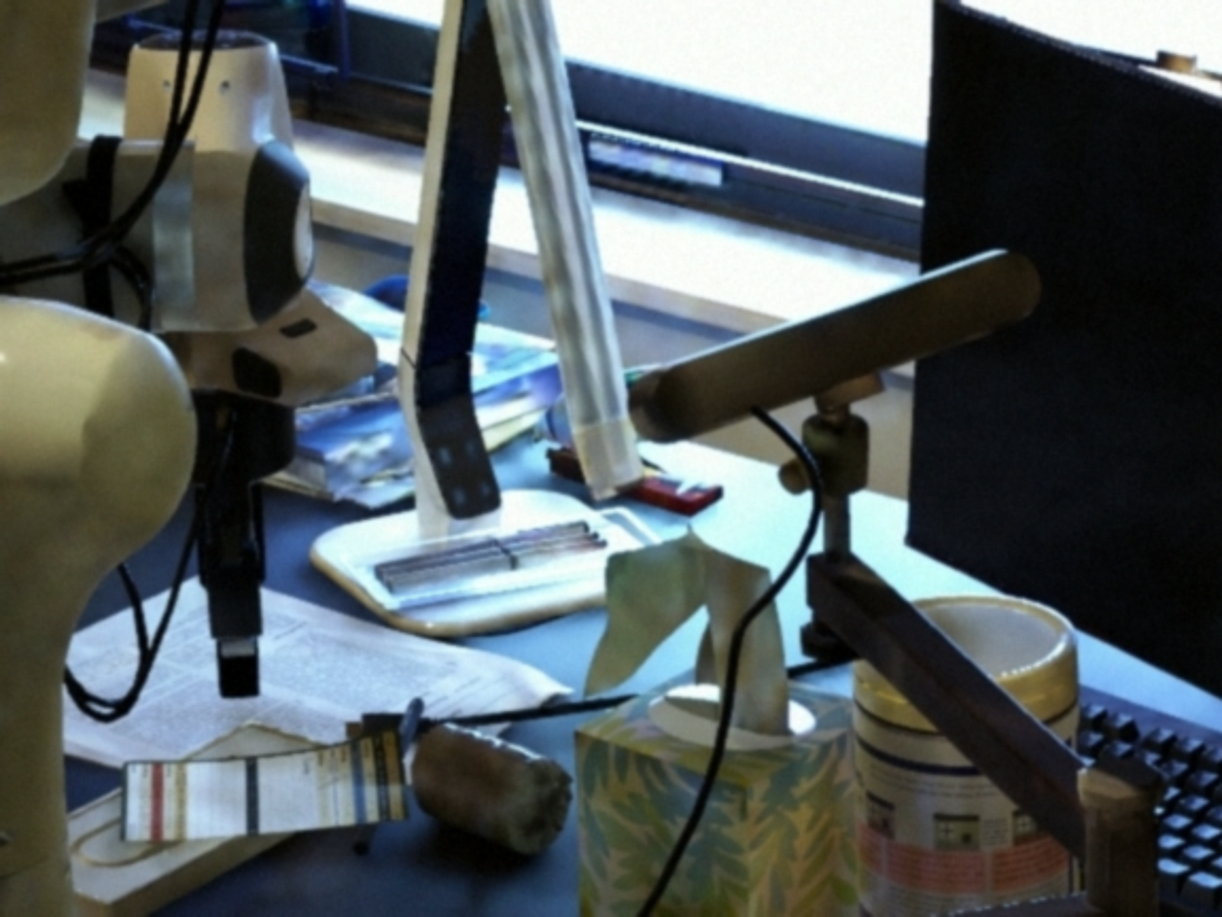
(1) Would a 0.07 ft slot accommodate the wrapped bandage roll at x=537, y=788 widthwise?
(A) Yes
(B) No
Solution: (B)
(2) Depth reading at the wrapped bandage roll at x=537, y=788?
(A) 9 ft
(B) 18 ft
Solution: (A)
